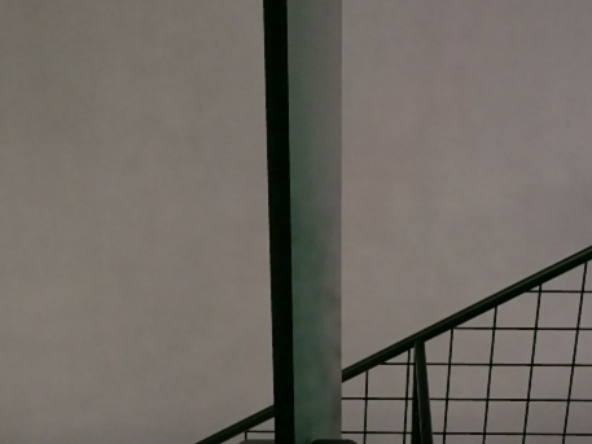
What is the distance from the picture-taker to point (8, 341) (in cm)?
56.0

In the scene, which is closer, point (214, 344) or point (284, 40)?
point (284, 40)

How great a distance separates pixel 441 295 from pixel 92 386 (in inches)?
7.09

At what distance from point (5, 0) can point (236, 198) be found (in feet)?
0.433

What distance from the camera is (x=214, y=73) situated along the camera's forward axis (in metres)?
0.503

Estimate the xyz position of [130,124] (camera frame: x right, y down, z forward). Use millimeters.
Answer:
(-74, -43, 513)

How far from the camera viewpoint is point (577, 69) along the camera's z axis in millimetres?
499

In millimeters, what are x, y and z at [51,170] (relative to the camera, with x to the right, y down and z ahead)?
(-111, -23, 523)

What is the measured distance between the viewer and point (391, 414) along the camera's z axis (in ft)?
1.890

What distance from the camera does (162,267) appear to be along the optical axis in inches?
21.37

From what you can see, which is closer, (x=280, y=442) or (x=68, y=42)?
(x=280, y=442)

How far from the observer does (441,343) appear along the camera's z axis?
0.558m

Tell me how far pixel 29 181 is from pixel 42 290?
0.056 metres

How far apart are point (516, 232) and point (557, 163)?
3.9 cm

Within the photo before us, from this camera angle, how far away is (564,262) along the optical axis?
12.81 inches

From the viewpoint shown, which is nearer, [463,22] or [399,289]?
[463,22]

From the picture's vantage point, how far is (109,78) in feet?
1.655
